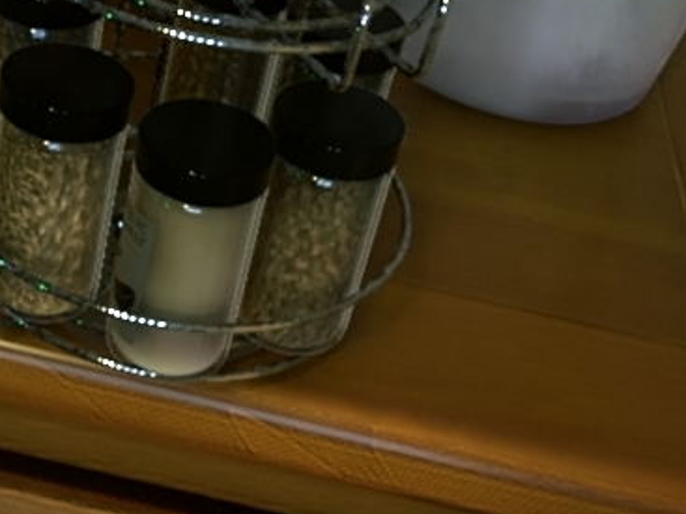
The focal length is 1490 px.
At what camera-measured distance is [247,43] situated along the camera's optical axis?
431 mm

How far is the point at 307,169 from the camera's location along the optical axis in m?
0.48

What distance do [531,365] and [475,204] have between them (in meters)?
0.10

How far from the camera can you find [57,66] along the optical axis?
0.48 m

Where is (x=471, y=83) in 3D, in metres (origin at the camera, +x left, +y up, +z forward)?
(-0.061, 0.083, 0.726)

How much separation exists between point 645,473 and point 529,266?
117mm

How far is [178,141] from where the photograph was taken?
1.497 ft

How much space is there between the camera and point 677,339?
627mm

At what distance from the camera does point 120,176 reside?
0.62m

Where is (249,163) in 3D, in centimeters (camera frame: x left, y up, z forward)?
(2.9, 2.9, 45.5)

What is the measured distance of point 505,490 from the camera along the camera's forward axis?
554 millimetres

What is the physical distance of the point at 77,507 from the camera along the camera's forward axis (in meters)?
0.62

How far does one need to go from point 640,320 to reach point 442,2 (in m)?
0.24

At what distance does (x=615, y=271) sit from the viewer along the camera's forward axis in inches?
25.79

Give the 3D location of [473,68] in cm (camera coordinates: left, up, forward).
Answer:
(-6.1, 9.0, 72.0)

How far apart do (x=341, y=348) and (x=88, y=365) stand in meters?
0.10
